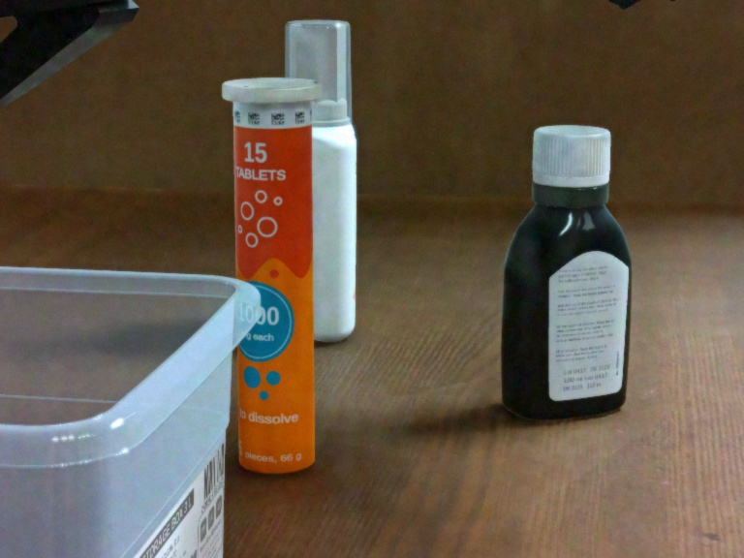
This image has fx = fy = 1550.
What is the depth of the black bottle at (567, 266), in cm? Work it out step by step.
Real size ≈ 9.5 cm
Endpoints: (563, 419), (570, 177)
Apparent size = √((570 - 563)² + (419 - 177)²) = 242 px
Distance from the camera = focal length · real size / apparent size = 1550 · 9.5 / 242 = 60.8 cm
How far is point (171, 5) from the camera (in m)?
1.087
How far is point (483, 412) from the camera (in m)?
0.622
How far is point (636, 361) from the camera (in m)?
0.692
